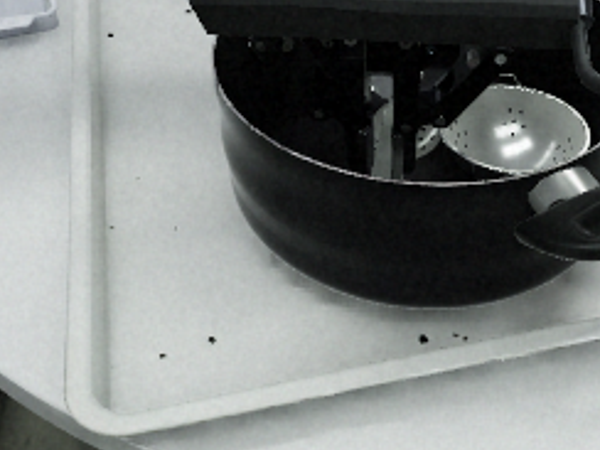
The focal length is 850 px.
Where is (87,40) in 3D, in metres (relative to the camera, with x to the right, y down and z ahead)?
(-0.157, -0.137, 0.660)

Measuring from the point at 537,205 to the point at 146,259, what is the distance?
0.238 metres

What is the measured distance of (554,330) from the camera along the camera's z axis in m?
0.418

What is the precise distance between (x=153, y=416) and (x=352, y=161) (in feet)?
0.560

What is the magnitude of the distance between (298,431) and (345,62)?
0.183 meters

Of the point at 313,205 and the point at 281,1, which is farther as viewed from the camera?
the point at 313,205

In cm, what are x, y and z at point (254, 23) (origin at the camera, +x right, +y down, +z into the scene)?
(-1.5, -7.0, 30.2)

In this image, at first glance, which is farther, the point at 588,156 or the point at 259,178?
the point at 259,178

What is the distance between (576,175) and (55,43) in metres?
0.472

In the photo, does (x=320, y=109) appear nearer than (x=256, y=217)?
Yes

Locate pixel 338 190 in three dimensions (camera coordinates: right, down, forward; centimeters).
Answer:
(1.9, -1.6, 40.9)

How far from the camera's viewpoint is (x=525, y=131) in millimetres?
562

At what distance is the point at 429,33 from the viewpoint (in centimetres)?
29.4

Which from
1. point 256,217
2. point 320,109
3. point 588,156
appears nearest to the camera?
point 588,156

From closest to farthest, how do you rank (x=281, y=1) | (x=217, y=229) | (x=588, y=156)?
(x=281, y=1) → (x=588, y=156) → (x=217, y=229)

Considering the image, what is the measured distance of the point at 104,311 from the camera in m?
0.479

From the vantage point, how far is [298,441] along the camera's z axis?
418mm

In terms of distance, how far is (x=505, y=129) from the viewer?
1.856 feet

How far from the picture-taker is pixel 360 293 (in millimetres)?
450

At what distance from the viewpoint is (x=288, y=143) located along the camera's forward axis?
1.912 ft

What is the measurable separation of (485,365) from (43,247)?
27.6cm

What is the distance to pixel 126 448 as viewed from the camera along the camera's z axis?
1.420 ft

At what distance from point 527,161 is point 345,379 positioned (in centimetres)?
22.9
